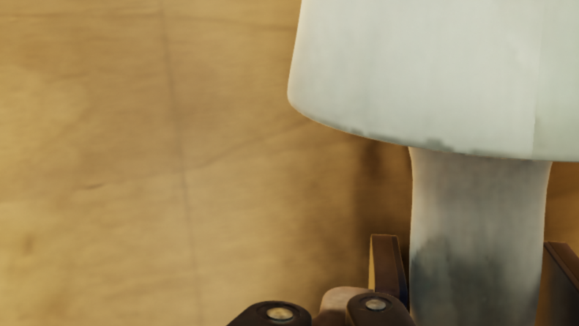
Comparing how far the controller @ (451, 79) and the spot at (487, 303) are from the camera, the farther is the spot at (487, 303).
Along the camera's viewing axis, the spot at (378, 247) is 15.5 cm out.
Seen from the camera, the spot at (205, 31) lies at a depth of 20.0 cm.
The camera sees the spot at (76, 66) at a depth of 20.2 cm.
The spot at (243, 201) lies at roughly 18.8 cm from the camera.
